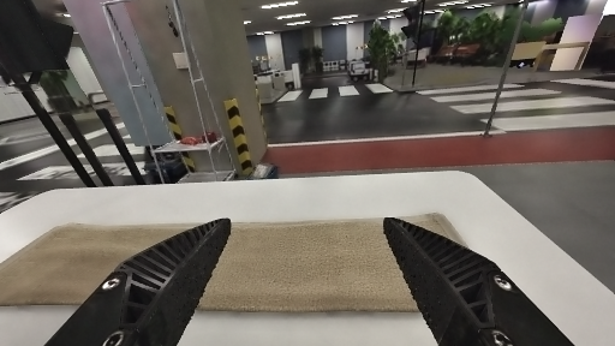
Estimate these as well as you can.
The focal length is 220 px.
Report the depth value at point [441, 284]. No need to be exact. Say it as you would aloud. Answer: Eight centimetres
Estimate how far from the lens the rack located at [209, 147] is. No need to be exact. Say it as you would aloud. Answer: One hundred eighty-five centimetres
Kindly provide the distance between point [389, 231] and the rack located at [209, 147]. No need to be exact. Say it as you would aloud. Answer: One hundred ninety-six centimetres
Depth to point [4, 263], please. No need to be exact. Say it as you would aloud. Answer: Thirty-nine centimetres
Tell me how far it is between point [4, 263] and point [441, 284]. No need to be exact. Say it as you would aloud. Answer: Sixty-eight centimetres
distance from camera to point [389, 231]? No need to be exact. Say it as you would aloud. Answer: Twelve centimetres
